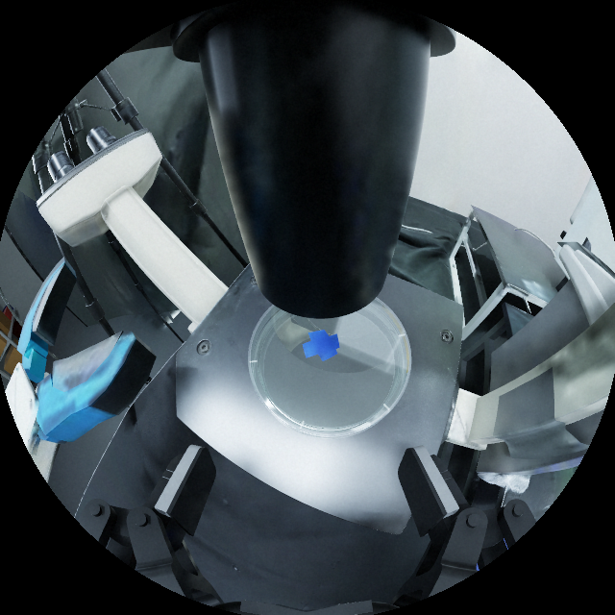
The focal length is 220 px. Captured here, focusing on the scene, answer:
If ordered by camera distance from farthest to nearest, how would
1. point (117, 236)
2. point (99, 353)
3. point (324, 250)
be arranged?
point (117, 236) → point (99, 353) → point (324, 250)

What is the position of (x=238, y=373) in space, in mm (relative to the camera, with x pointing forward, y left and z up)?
(132, 45, -43)

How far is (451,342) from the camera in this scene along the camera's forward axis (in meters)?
0.14

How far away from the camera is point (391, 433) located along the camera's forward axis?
0.344 feet

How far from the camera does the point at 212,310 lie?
163 millimetres

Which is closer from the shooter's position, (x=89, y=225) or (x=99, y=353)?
(x=99, y=353)

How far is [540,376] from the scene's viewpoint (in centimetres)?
6.0

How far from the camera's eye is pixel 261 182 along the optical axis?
0.102 ft

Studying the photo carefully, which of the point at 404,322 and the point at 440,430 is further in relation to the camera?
the point at 404,322

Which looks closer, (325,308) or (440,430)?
(325,308)

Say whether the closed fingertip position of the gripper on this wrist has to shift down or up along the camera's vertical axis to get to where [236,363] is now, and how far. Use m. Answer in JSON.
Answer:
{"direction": "up", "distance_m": 0.029}

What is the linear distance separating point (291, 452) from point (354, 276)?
10.6 cm

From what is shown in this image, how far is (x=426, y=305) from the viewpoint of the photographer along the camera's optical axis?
15.6 cm

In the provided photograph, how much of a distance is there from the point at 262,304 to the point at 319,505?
5.64 inches

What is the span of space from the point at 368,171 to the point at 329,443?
12.4 cm

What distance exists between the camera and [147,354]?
0.320 feet

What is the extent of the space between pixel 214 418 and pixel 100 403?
7.1 cm

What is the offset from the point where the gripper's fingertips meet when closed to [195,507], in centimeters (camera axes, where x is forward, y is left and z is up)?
(-3.0, 4.3, -1.0)

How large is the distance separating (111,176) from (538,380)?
1.095 feet

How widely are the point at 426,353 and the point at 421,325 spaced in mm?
23

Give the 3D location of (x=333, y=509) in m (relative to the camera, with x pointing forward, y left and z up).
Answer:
(0.081, -0.014, -0.110)

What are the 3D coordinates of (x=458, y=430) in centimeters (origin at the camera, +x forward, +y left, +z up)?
(10.8, -10.6, -8.6)

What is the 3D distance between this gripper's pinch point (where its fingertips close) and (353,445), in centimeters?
3.7

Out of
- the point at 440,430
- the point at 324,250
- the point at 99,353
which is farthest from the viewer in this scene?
the point at 440,430

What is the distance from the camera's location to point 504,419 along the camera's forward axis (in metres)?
0.07

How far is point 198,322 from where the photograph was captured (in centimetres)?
16.4

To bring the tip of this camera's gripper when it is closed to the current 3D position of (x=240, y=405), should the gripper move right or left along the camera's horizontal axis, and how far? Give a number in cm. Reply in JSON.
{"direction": "left", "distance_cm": 4.1}
